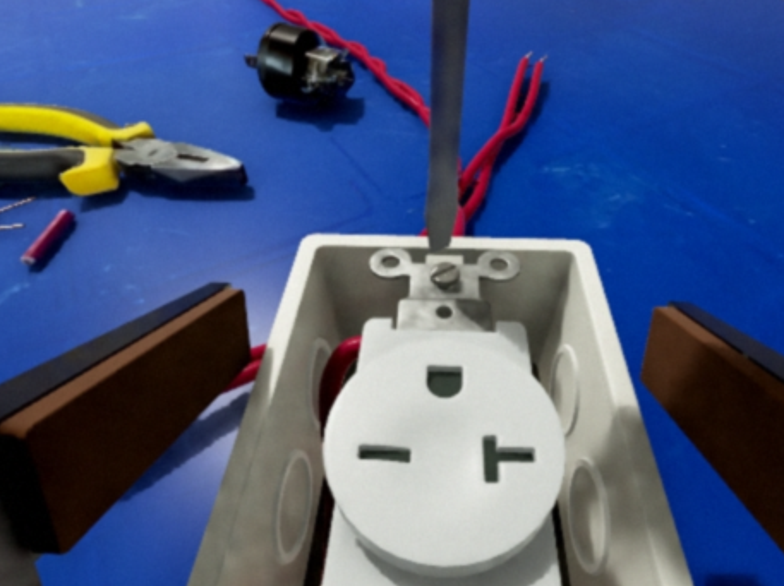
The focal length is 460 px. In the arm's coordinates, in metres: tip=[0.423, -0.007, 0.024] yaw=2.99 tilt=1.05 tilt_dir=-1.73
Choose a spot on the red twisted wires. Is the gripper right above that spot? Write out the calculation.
Red twisted wires: pixel (489, 156)
Going straight down, the gripper lands at: (443, 356)
Error right in the picture ≈ 0.018 m
Error up in the picture ≈ 0.139 m
Picture right, in the arm's axes = (cos(yaw), sin(yaw)) = (cos(2.99), sin(2.99)) = (-0.989, 0.151)
Picture up, in the arm's axes = (-sin(yaw), cos(yaw)) = (-0.151, -0.989)
Move = error right × picture right + error up × picture up = 0.018 × (-0.989, 0.151) + 0.139 × (-0.151, -0.989) = (-0.039, -0.135) m
Target = tip + move = (0.423, -0.007) + (-0.039, -0.135) = (0.384, -0.142) m
Length of the move = √((-0.039)² + (-0.135)²) = 0.141 m
Lined up (within 0.02 m)? 0.141 ≥ 0.02, so no
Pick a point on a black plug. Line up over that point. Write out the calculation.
Black plug: pixel (307, 77)
Going straight down, the gripper lands at: (443, 356)
Error right in the picture ≈ -0.074 m
Error up in the picture ≈ 0.187 m
Picture right, in the arm's axes = (cos(yaw), sin(yaw)) = (cos(2.99), sin(2.99)) = (-0.989, 0.151)
Picture up, in the arm's axes = (-sin(yaw), cos(yaw)) = (-0.151, -0.989)
Move = error right × picture right + error up × picture up = -0.074 × (-0.989, 0.151) + 0.187 × (-0.151, -0.989) = (0.045, -0.196) m
Target = tip + move = (0.423, -0.007) + (0.045, -0.196) = (0.468, -0.203) m
Length of the move = √(0.045² + (-0.196)²) = 0.201 m
Lined up to begin with (within 0.02 m)? 0.201 ≥ 0.02, so no
